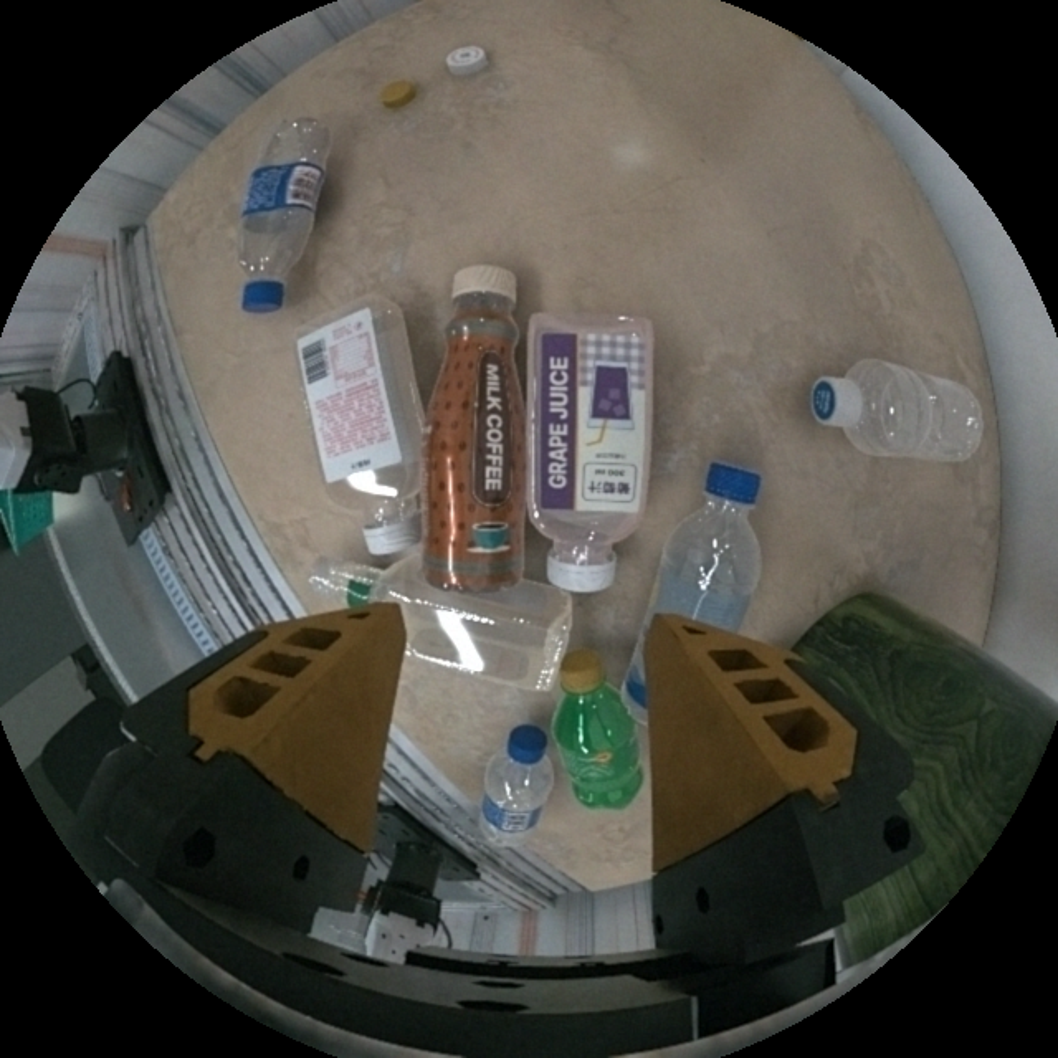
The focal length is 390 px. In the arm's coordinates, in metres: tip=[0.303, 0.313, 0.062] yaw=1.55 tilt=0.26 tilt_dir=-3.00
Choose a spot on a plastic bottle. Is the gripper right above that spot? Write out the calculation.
Plastic bottle: pixel (595, 509)
Where the gripper would land: (544, 513)
Gap right in the image ≈ 0.026 m
Gap up in the image ≈ 0.004 m
Image right, in the arm's axes = (cos(yaw), sin(yaw)) = (cos(1.55), sin(1.55)) = (0.021, 1.000)
Image up, in the arm's axes = (-sin(yaw), cos(yaw)) = (-1.000, 0.021)
Move = gap right × image right + gap up × image up = 0.026 × (0.021, 1.000) + 0.004 × (-1.000, 0.021) = (-0.003, 0.026) m
New position = tip + move = (0.303, 0.313) + (-0.003, 0.026) = (0.300, 0.339) m
Length of the move = √((-0.003)² + 0.026²) = 0.026 m
Lined up (within 0.02 m)? 0.026 ≥ 0.02, so no
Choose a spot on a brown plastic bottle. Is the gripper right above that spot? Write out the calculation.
Brown plastic bottle: pixel (462, 496)
Where the gripper would land: (544, 513)
Gap right in the image ≈ -0.039 m
Gap up in the image ≈ 0.011 m
Image right, in the arm's axes = (cos(yaw), sin(yaw)) = (cos(1.55), sin(1.55)) = (0.021, 1.000)
Image up, in the arm's axes = (-sin(yaw), cos(yaw)) = (-1.000, 0.021)
Move = gap right × image right + gap up × image up = -0.039 × (0.021, 1.000) + 0.011 × (-1.000, 0.021) = (-0.012, -0.039) m
New position = tip + move = (0.303, 0.313) + (-0.012, -0.039) = (0.291, 0.274) m
Length of the move = √((-0.012)² + (-0.039)²) = 0.041 m
Lined up (within 0.02 m)? 0.041 ≥ 0.02, so no
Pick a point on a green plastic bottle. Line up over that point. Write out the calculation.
Green plastic bottle: pixel (597, 716)
Where the gripper would land: (544, 513)
Gap right in the image ≈ 0.043 m
Gap up in the image ≈ -0.131 m
Image right, in the arm's axes = (cos(yaw), sin(yaw)) = (cos(1.55), sin(1.55)) = (0.021, 1.000)
Image up, in the arm's axes = (-sin(yaw), cos(yaw)) = (-1.000, 0.021)
Move = gap right × image right + gap up × image up = 0.043 × (0.021, 1.000) + (-0.131) × (-1.000, 0.021) = (0.132, 0.040) m
New position = tip + move = (0.303, 0.313) + (0.132, 0.040) = (0.435, 0.353) m
Length of the move = √(0.132² + 0.040²) = 0.138 m
Lined up already (within 0.02 m)? 0.138 ≥ 0.02, so no
